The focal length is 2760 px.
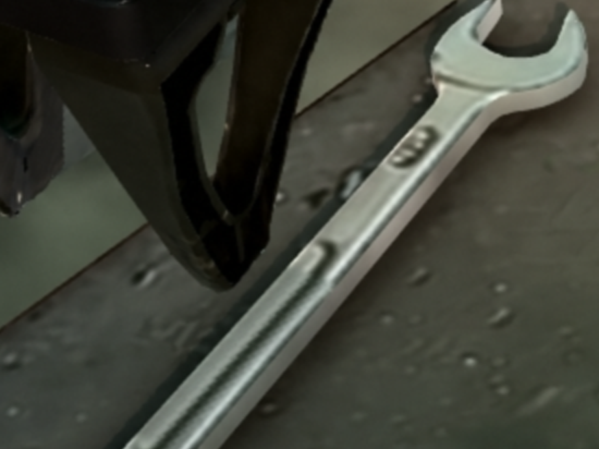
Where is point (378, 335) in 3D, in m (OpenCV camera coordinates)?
(0.013, 0.019, 0.469)

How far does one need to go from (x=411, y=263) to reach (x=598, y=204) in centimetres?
3.5

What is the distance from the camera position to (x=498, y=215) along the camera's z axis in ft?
1.60

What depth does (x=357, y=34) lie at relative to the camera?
0.53 meters

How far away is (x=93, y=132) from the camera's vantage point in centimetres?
37.0

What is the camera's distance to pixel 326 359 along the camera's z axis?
46.7cm

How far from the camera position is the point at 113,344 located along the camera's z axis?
0.48m

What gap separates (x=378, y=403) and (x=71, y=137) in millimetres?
95

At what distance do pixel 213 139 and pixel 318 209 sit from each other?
28 millimetres

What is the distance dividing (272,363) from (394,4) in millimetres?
100

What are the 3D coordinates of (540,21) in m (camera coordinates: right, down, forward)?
(0.046, -0.039, 0.524)

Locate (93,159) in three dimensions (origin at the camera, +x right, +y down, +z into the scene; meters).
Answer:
(-0.038, -0.012, 0.511)

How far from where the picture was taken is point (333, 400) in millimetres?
460

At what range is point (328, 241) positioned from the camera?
478 mm

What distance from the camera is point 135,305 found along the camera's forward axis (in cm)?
48.4

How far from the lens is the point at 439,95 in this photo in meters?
0.50
